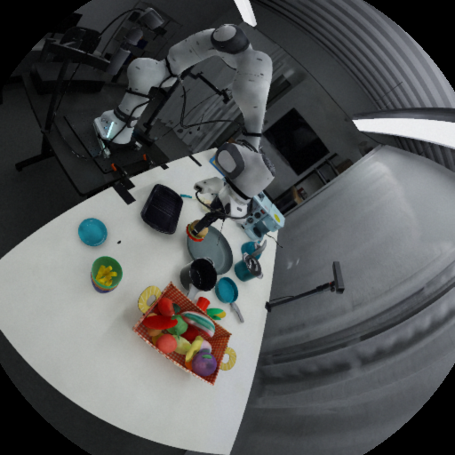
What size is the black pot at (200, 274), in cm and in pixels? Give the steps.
True size ≈ 11.1 cm
Opposite edges: (190, 262), (207, 291)
Size in pixels = √((207 − 190)² + (291 − 262)²) = 34 px
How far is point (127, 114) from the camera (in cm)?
56.1
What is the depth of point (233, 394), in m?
0.459
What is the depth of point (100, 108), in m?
0.732
